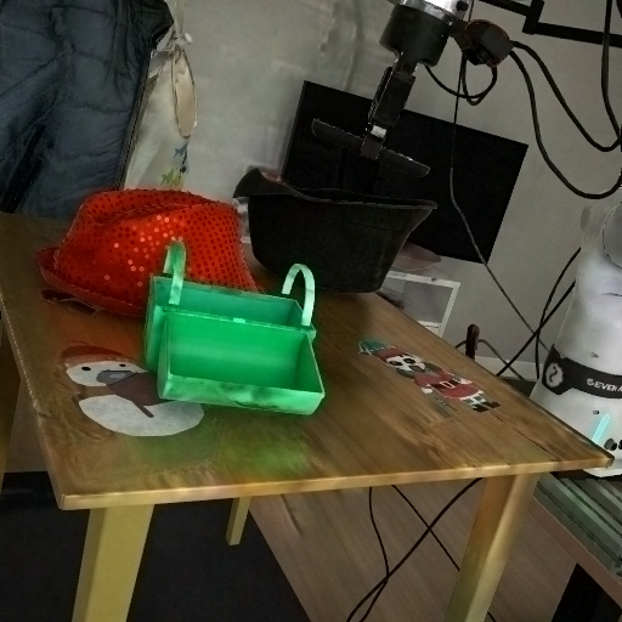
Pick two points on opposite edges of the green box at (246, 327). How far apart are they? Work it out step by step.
Real span ≈ 14.4 cm
Endpoints: (145, 316), (315, 335)
Apparent span = √((315 - 145)² + (335 - 316)²) = 171 px
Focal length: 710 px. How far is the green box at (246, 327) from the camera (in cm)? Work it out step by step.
Distance from the camera = focal length × real span / apparent span = 710 × 14.4 / 171 = 59.8 cm
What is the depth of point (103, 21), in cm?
99.5
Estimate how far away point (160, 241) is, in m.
0.693
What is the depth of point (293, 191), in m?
0.867
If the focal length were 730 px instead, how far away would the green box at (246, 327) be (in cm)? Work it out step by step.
Distance from the camera = focal length × real span / apparent span = 730 × 14.4 / 171 = 61.5 cm
